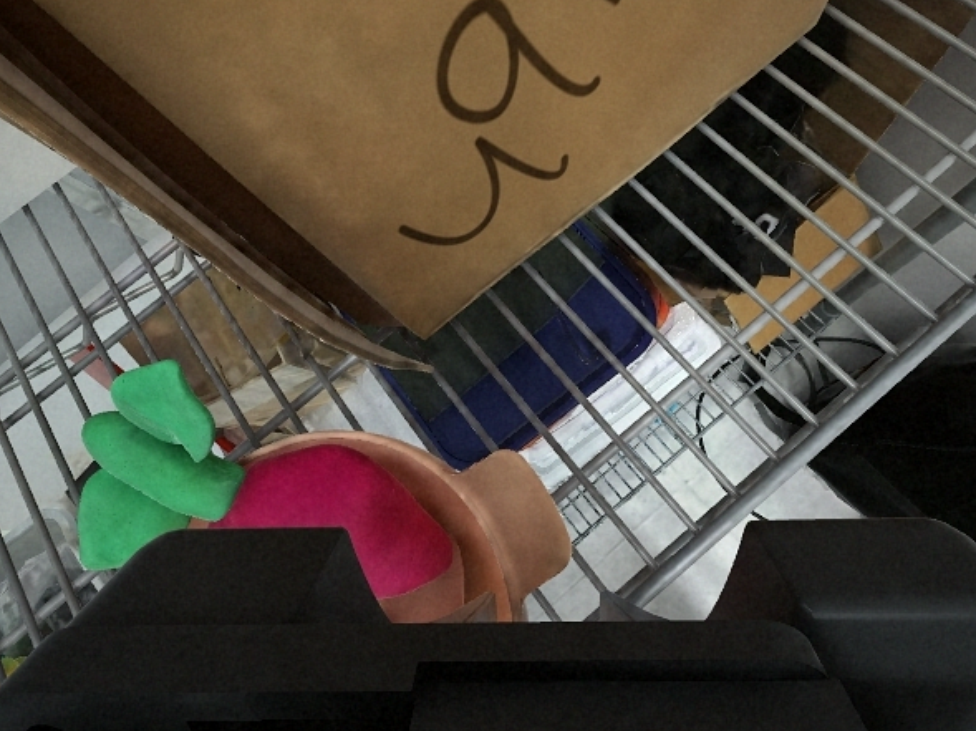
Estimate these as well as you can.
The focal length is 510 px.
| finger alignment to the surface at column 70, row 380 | 23 cm to the left, 2 cm up |
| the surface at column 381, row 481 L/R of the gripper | Left |
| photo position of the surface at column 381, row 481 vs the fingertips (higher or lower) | Higher |
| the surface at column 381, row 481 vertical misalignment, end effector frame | 3 cm up |
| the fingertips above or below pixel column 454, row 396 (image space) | Below |
